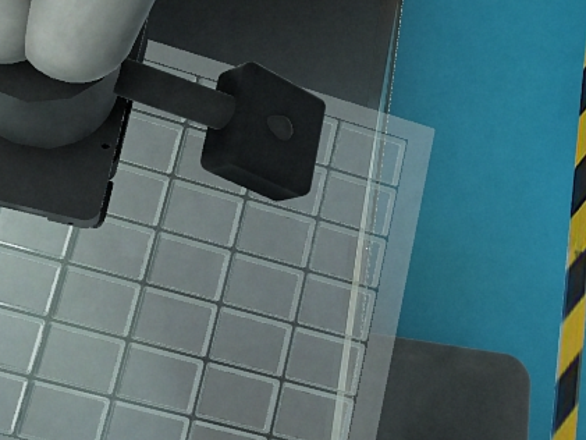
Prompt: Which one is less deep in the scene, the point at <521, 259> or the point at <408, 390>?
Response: point at <408, 390>

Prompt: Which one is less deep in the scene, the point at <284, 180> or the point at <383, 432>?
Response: point at <284, 180>

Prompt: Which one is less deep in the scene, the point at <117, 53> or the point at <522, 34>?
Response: point at <117, 53>

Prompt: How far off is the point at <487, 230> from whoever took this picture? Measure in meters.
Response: 1.373

